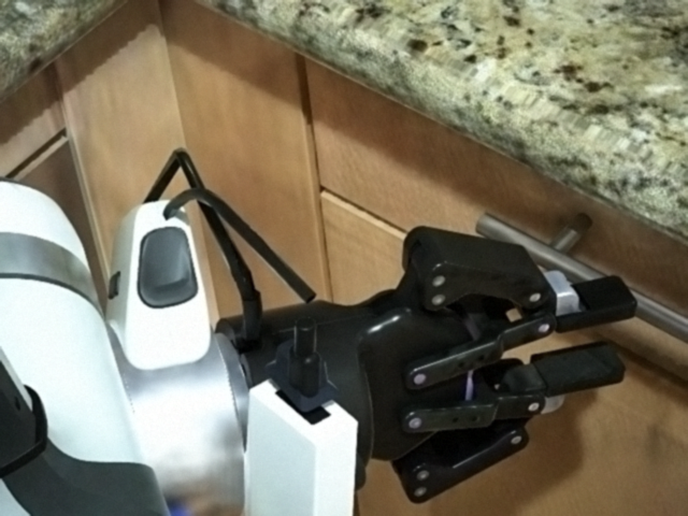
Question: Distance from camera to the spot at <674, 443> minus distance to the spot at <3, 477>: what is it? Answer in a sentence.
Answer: Measured from the camera, the spot at <674, 443> sits behind the spot at <3, 477> by 39.0cm.

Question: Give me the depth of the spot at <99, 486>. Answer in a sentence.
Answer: The scene depth at the spot at <99, 486> is 60.1cm.

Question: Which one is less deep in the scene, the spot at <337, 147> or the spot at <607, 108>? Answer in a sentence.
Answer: Of the spot at <337, 147> and the spot at <607, 108>, the shallower in depth is the spot at <607, 108>.

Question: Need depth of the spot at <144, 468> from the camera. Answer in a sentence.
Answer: As far as I can tell, the spot at <144, 468> is 63.4cm from the camera.

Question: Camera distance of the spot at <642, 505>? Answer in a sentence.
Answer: Seen from the camera, the spot at <642, 505> lies at a depth of 101.5cm.

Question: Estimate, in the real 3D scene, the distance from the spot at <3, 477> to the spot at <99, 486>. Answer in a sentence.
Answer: The actual distance between the spot at <3, 477> and the spot at <99, 486> is close to 4.1cm.

